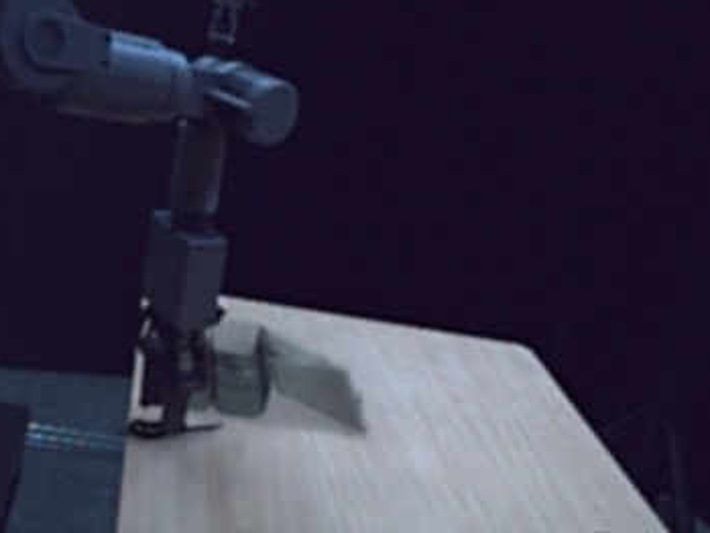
> Distance from the point at (186,277) to the clear plastic organizer box at pixel (232,377) (meters)? Tell me briefly.
Around 0.26 m, point to point.
> Who's closer to the camera, the clear plastic organizer box at pixel (232,377) or the point at (186,277)? Tell me briefly.
The point at (186,277) is nearer the lens.
> What's nearer the camera in this picture, the point at (688,11) or the point at (381,387)? Tell me briefly.
Pretty sure it's the point at (381,387).
> what is distance between the point at (239,92) and the point at (385,9)
(in meters) Tell me briefly.
Around 1.60 m.
> Tell me how far into the scene the point at (554,416) sits, measured from the camera. (in meters) Tell me briefly.
1.41 m.
